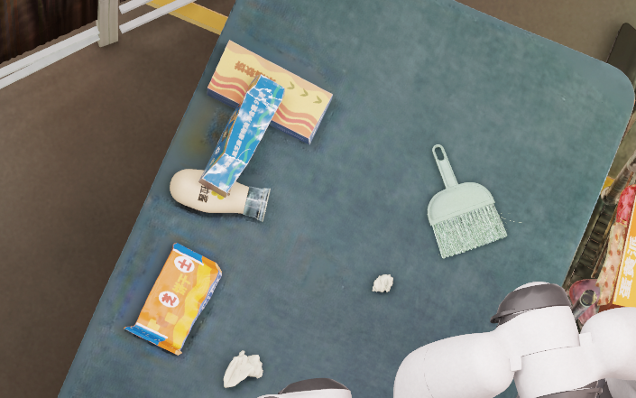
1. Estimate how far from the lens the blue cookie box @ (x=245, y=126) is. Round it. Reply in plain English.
It's roughly 4.4 m from the lens.
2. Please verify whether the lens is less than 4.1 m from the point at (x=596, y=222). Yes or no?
no
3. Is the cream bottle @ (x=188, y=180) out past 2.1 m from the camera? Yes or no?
yes
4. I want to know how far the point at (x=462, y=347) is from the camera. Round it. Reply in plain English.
Around 3.9 m.
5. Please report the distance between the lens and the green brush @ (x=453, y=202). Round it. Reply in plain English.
That's 4.5 m.
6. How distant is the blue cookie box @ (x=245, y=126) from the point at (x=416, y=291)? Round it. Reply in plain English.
It comes to 0.4 m.
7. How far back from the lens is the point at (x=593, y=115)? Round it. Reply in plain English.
4.6 m from the camera.
